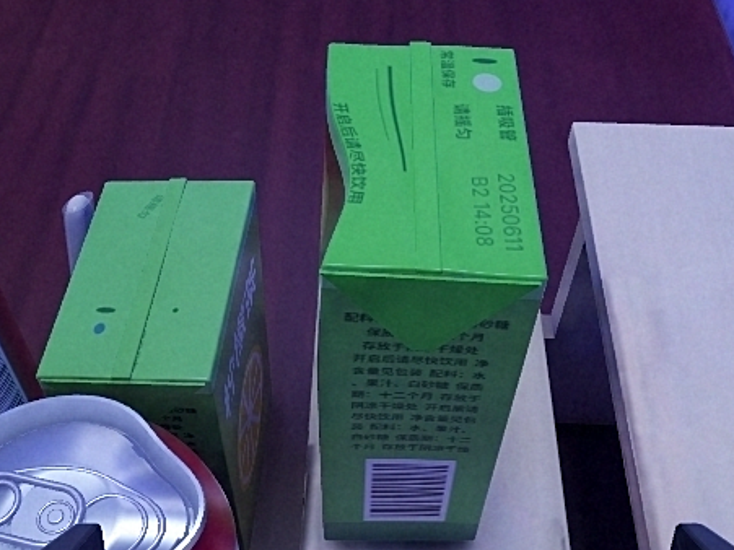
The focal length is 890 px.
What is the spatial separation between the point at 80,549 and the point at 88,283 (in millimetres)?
129

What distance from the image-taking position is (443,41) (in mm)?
468

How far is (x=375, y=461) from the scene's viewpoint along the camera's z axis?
0.197 m

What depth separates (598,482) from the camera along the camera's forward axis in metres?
0.304

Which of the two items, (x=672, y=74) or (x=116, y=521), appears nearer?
(x=116, y=521)

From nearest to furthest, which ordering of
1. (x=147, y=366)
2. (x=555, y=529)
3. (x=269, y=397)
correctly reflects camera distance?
(x=147, y=366)
(x=555, y=529)
(x=269, y=397)

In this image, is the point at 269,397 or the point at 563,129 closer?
the point at 269,397

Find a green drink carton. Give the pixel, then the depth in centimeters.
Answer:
(450,150), 16.8 centimeters

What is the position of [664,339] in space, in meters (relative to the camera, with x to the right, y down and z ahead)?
(0.067, 0.014, 0.201)

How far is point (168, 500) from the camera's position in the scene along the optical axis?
178mm

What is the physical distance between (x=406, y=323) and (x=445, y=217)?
0.020m

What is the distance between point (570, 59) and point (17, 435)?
0.355 metres

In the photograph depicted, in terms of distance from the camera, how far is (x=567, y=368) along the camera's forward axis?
0.293m

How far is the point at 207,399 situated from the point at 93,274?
1.78 inches

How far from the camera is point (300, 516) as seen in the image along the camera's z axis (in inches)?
11.54

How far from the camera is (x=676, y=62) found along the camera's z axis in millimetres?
460

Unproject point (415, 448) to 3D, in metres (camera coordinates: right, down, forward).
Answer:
(0.011, 0.038, 0.192)

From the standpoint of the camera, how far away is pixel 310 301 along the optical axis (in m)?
0.353
